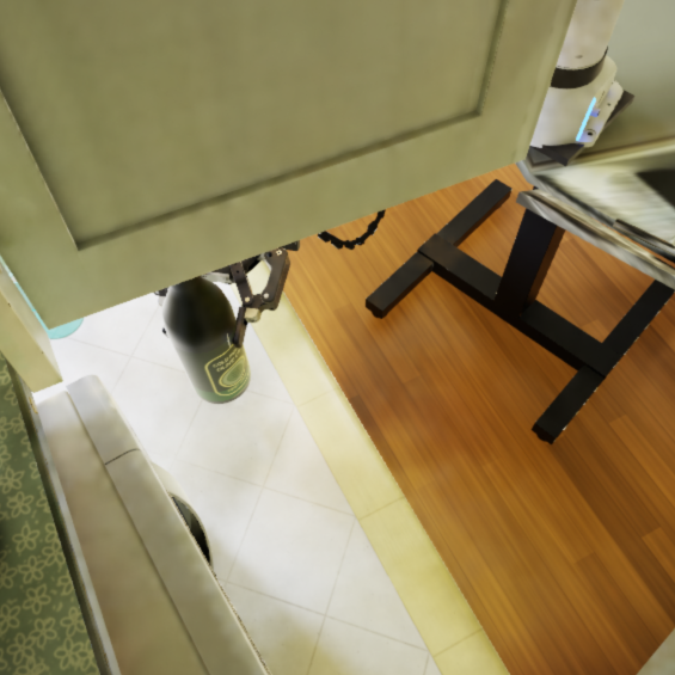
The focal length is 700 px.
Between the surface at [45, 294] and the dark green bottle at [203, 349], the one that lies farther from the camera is the dark green bottle at [203, 349].
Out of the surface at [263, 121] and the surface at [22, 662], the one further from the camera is the surface at [263, 121].
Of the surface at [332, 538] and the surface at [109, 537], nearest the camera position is the surface at [109, 537].
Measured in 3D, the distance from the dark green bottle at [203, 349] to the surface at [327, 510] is 243 millimetres.
